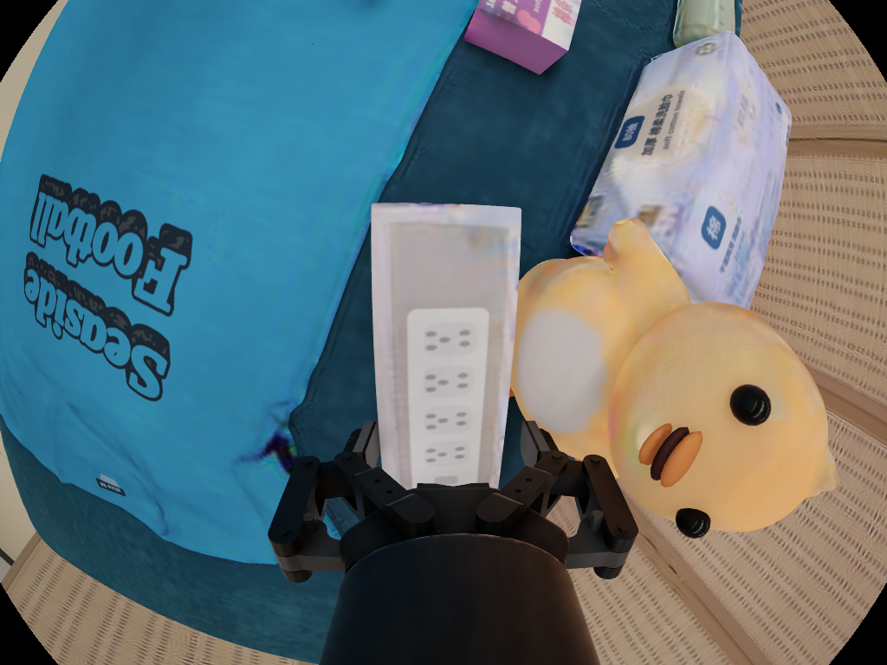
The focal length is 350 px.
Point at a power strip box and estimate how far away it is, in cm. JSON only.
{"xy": [419, 270], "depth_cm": 17.5}
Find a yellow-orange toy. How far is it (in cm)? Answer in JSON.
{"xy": [744, 452], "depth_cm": 7.4}
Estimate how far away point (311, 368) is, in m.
0.240
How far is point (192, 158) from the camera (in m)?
0.180
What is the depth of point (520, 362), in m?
0.198
